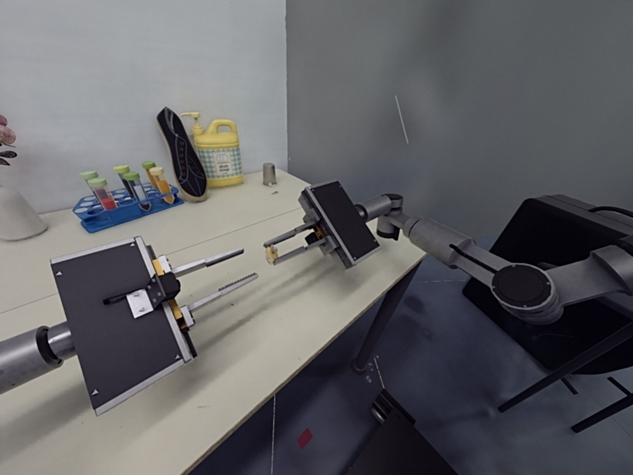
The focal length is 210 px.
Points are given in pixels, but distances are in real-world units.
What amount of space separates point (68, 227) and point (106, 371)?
0.61 metres

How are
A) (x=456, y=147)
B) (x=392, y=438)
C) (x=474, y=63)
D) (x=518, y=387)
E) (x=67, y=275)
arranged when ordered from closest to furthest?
(x=67, y=275) → (x=392, y=438) → (x=518, y=387) → (x=474, y=63) → (x=456, y=147)

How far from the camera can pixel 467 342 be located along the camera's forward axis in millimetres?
1188

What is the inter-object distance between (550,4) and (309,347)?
1.90 metres

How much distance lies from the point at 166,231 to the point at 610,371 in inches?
69.71

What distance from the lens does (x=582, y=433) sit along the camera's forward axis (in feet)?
2.93

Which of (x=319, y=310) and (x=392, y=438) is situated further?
(x=392, y=438)

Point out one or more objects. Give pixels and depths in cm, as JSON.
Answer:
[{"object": "yellow detergent bottle", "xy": [225, 168], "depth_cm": 80.3}, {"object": "blue test tube rack", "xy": [91, 220], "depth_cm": 59.2}]

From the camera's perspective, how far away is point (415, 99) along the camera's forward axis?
3.678ft

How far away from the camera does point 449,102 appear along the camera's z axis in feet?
3.90

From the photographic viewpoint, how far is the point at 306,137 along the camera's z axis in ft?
3.50

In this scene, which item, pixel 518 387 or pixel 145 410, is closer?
pixel 145 410

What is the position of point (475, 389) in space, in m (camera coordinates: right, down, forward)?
(0.742, 0.705, 1.000)

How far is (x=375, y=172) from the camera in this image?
130.3 centimetres

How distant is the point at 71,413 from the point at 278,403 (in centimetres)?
81.1

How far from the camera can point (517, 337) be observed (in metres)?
1.18

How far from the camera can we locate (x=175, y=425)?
0.27m

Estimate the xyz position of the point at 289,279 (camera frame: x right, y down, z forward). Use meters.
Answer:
(-0.060, 0.092, 0.473)
